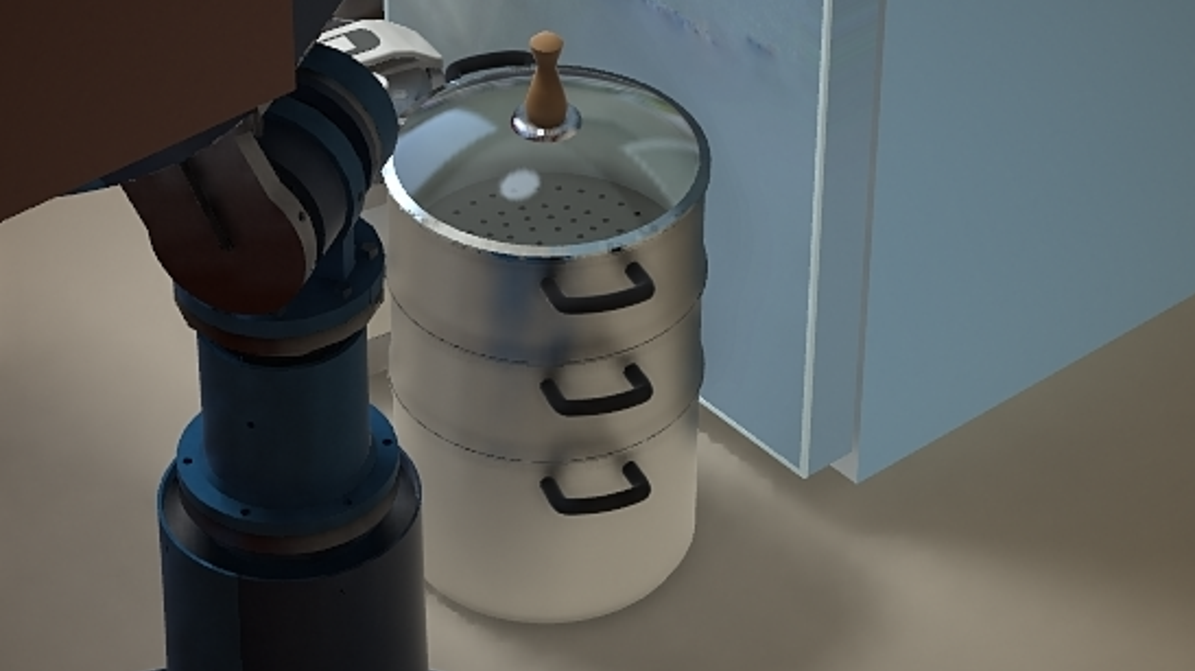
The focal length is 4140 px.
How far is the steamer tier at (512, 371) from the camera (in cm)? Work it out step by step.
Real size: about 25.3 cm
Edge pixels: (388, 371), (702, 371)
Size in the image = 702 - 388 = 314 px
Depth = focal length * real size / size in the image = 4140 * 25.3 / 314 = 333.6 cm
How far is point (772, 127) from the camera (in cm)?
332.9
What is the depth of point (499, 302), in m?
3.197
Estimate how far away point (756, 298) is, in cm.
344.4
